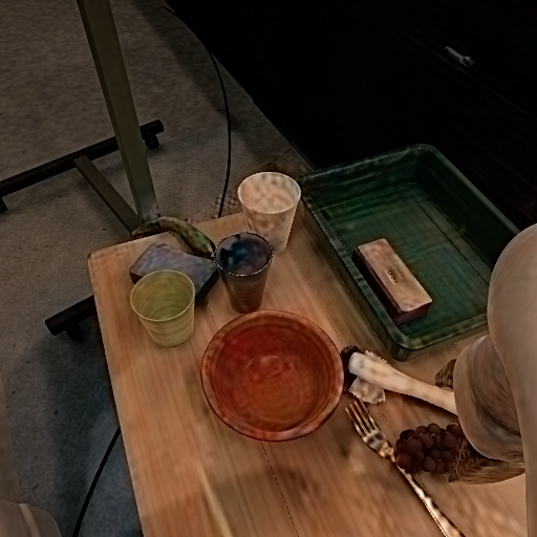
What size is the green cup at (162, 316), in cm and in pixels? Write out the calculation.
Actual span ≈ 10.0 cm
Edge pixels: (162, 270), (162, 345)
Span in pixels = 345 − 270 = 75 px
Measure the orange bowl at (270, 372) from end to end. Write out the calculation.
Actual span ≈ 16.2 cm
Edge pixels: (201, 375), (343, 375)
Span in pixels = 343 − 201 = 142 px
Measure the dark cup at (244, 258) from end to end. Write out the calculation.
Actual span ≈ 11.2 cm
Edge pixels: (235, 232), (261, 305)
Span in pixels = √((261 − 235)² + (305 − 232)²) = 77 px
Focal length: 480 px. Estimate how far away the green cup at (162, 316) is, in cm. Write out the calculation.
Distance = focal length × actual span / span in pixels = 480 × 10.0 / 75 = 64.0 cm
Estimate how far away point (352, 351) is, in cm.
61.8
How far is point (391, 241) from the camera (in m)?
0.769
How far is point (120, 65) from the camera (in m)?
0.880
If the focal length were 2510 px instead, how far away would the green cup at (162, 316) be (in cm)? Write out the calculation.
Distance = focal length × actual span / span in pixels = 2510 × 10.0 / 75 = 334.7 cm
